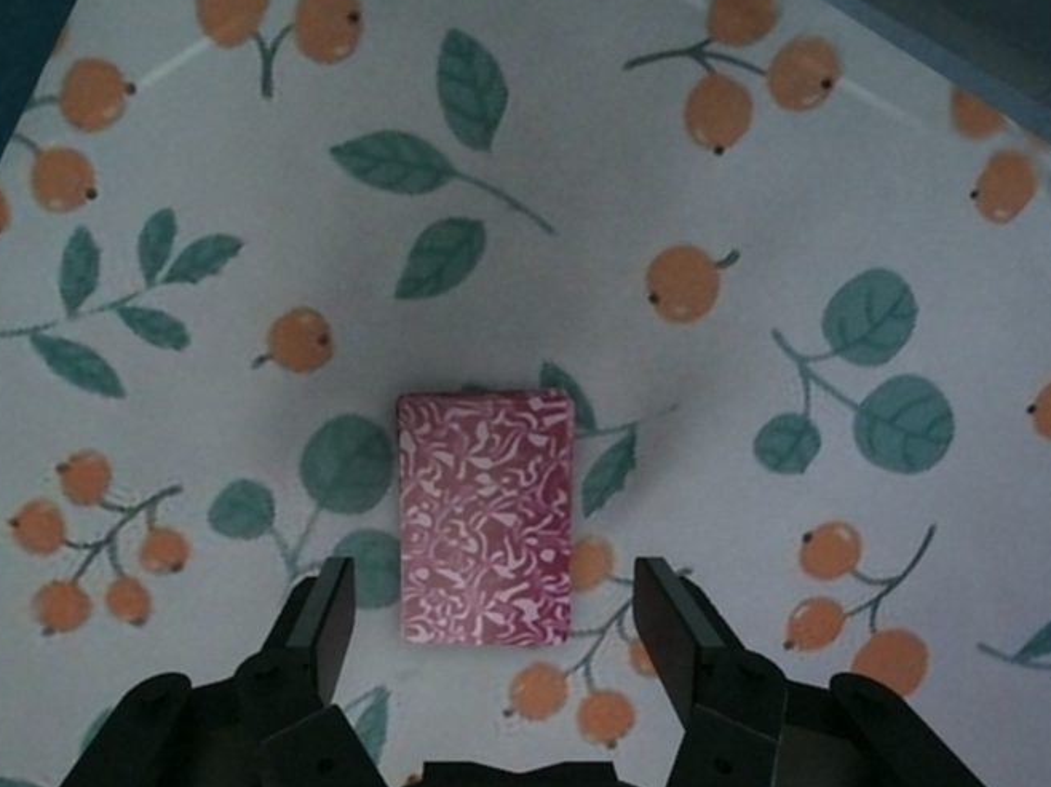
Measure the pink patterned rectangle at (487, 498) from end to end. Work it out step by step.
True size ≈ 8.7 cm
Edge pixels: (487, 397), (487, 644)
Size in pixels = 644 − 397 = 247 px
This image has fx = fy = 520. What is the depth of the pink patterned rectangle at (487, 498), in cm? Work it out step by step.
Depth = focal length × true size ÷ size in pixels = 520 × 8.7 ÷ 247 = 18.3 cm
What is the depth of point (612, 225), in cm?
16.6
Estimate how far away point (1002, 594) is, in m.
0.183
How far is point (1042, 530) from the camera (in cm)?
18.0
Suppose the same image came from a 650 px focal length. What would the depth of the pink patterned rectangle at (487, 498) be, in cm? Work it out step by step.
Depth = focal length × true size ÷ size in pixels = 650 × 8.7 ÷ 247 = 22.9 cm
